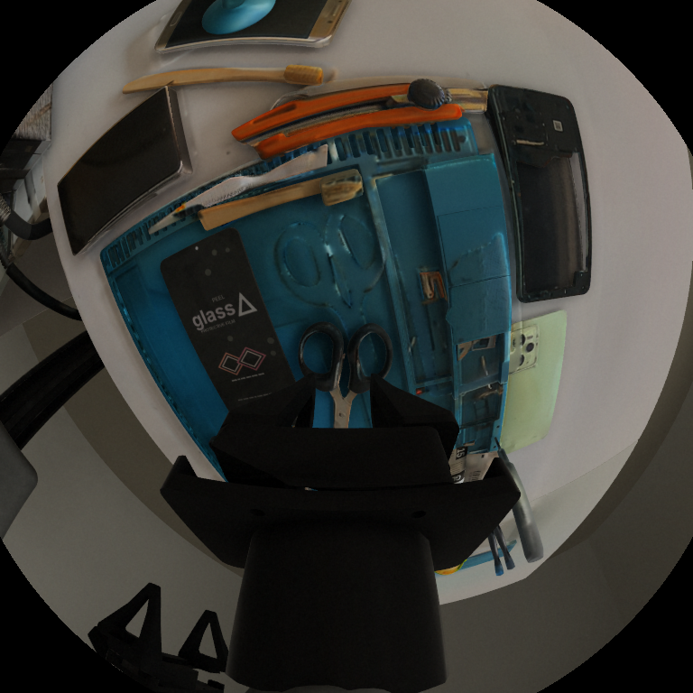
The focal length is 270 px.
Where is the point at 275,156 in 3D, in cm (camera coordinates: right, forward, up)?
(-4.2, 13.1, 11.3)

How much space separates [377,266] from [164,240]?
153mm

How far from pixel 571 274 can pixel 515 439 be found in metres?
0.179

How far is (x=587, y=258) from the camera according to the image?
0.504 feet

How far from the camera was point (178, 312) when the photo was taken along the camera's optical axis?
17.8cm

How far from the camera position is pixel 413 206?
0.493ft

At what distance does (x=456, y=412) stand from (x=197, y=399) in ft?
0.744

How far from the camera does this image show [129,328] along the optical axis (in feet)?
0.594

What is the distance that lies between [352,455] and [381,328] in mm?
118

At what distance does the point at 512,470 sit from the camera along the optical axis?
183mm

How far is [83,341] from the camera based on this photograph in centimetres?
40.6

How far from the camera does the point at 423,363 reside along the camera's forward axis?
20.0 centimetres

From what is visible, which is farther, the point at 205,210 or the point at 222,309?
the point at 222,309

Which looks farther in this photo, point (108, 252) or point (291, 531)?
point (108, 252)

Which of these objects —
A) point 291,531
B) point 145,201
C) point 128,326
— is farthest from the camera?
point 128,326

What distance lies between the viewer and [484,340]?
0.185 m

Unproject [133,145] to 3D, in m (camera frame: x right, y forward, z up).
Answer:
(-0.149, 0.111, 0.140)
